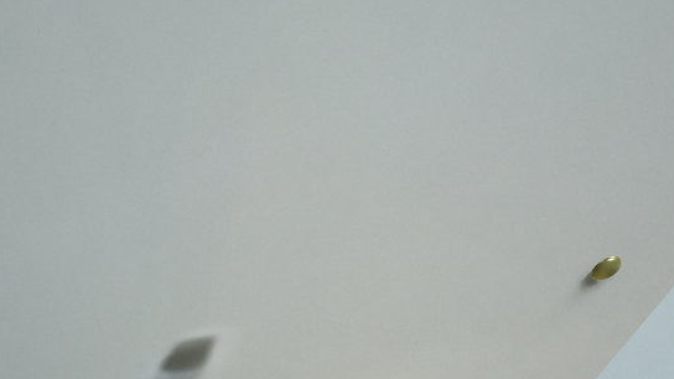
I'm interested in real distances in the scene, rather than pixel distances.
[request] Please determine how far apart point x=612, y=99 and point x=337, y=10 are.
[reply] About 69 millimeters
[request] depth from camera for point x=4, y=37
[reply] About 103 millimeters
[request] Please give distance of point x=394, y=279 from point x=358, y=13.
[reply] About 75 millimeters
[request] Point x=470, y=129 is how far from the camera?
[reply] About 149 millimeters
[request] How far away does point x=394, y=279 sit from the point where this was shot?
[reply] About 177 millimeters
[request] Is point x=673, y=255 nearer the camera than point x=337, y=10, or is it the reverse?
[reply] Point x=337, y=10
